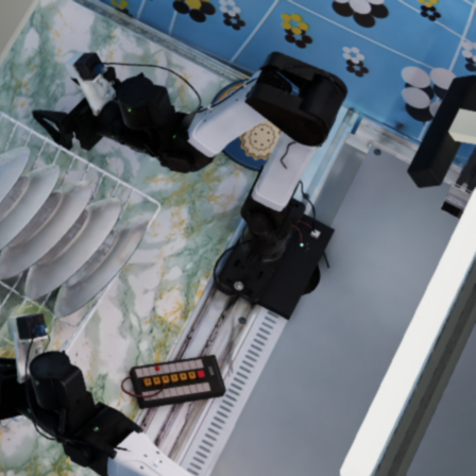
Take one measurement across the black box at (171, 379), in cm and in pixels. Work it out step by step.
Real size ≈ 6.6 cm
Edges: (169, 361), (175, 403)
Size in the image = √((175 − 169)² + (403 − 361)²) = 42 px
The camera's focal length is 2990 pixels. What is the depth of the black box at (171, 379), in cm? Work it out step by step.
Distance from the camera = focal length × real size / size in the image = 2990 × 6.6 / 42 = 469.9 cm
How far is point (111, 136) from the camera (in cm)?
448.7
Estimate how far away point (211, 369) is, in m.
4.450
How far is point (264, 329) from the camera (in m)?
4.524
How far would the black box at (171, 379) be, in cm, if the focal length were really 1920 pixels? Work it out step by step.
Distance from the camera = focal length × real size / size in the image = 1920 × 6.6 / 42 = 301.7 cm
